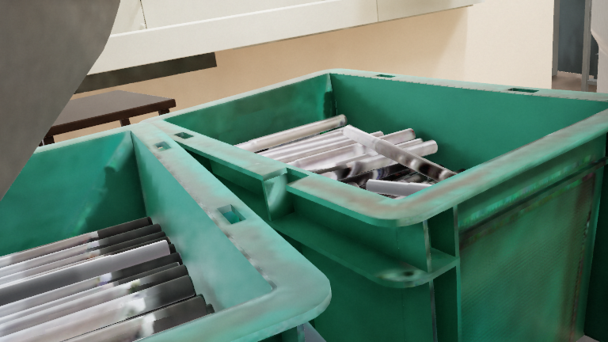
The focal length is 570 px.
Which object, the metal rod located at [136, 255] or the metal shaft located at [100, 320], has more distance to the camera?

metal rod

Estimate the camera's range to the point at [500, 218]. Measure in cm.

28.1

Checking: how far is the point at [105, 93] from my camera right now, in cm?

161.2

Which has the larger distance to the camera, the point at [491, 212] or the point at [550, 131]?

point at [550, 131]

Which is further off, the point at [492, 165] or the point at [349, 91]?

point at [349, 91]

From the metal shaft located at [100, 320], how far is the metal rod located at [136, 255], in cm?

7.5

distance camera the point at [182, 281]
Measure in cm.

28.6

